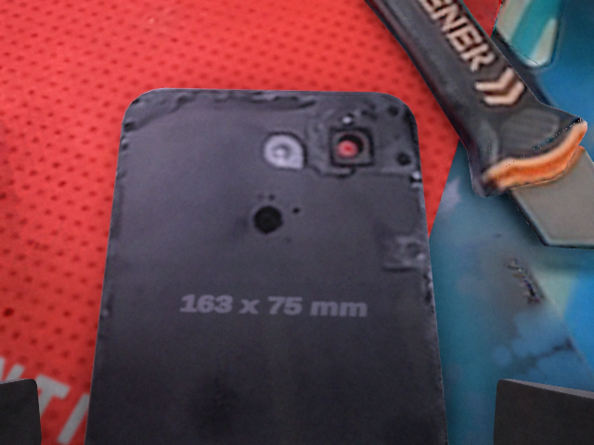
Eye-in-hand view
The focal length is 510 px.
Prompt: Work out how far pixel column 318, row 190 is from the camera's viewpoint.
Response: 4.7 inches.

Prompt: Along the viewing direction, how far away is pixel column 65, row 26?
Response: The depth is 5.5 inches.

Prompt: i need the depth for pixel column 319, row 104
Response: It's 4.9 inches away.

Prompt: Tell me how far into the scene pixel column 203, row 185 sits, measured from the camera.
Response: Looks like 4.7 inches.

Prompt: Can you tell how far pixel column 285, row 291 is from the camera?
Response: Depth: 4.4 inches.

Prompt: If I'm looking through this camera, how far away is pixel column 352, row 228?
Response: Looks like 4.6 inches.

